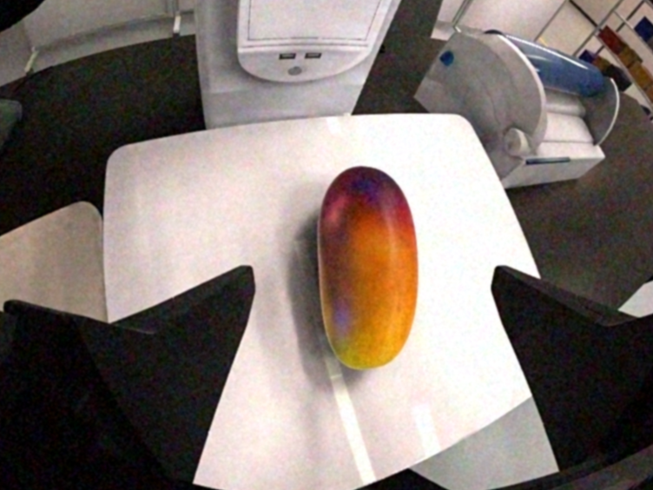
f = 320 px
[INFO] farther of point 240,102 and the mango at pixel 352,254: Point 240,102
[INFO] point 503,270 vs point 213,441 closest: Point 503,270
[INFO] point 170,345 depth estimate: 6.4 cm
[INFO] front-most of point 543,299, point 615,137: Point 543,299
